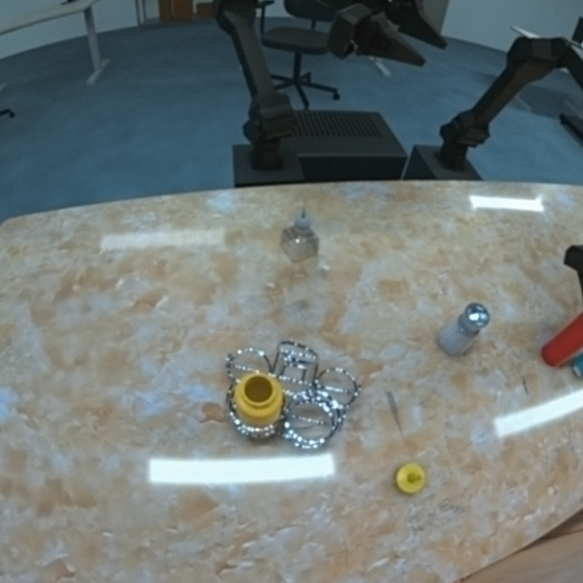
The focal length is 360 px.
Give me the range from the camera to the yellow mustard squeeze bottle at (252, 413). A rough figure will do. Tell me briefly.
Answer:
Approximately 31 cm.
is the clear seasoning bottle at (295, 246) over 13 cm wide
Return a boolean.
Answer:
False
